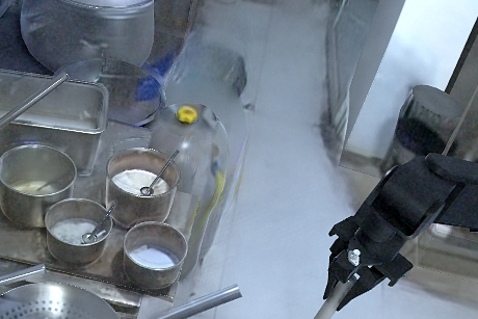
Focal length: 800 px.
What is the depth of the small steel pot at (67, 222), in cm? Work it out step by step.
Real span ≈ 14.9 cm
Edge pixels: (78, 197), (78, 264)
Span in the image = 264 - 197 = 67 px
Depth = focal length · real span / span in the image = 800 · 14.9 / 67 = 177.9 cm
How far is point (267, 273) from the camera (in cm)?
286.8
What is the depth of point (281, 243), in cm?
299.1
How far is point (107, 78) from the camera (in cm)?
251.6
